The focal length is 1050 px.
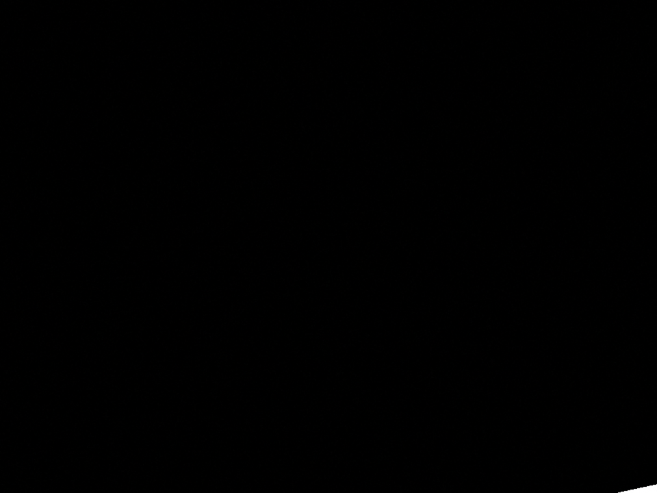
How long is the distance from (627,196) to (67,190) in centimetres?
141.6

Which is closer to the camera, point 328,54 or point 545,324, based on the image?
point 328,54

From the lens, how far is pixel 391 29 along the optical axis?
2.580 meters

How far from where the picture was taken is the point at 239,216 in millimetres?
2645

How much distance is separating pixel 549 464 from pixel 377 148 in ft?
3.204

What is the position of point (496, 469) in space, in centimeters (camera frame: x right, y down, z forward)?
(45.1, 59.8, 283.0)

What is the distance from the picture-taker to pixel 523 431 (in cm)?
281.4

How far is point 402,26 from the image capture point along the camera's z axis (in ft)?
8.467

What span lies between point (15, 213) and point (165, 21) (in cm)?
60.4

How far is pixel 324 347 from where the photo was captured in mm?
2729

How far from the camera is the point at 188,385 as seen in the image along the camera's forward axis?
2.723 meters

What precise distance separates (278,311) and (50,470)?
73.0 cm

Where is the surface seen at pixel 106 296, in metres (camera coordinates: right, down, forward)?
(-0.563, 0.128, 2.661)

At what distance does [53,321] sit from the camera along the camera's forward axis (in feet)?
8.741

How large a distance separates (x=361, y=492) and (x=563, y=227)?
0.881m

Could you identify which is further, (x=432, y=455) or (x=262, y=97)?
(x=432, y=455)

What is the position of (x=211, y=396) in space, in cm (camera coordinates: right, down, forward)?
(-30.4, 39.1, 273.3)

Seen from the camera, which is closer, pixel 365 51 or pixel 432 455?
pixel 365 51

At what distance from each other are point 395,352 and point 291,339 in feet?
0.898

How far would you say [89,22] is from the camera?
2.526m

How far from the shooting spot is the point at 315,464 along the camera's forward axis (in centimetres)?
279.1
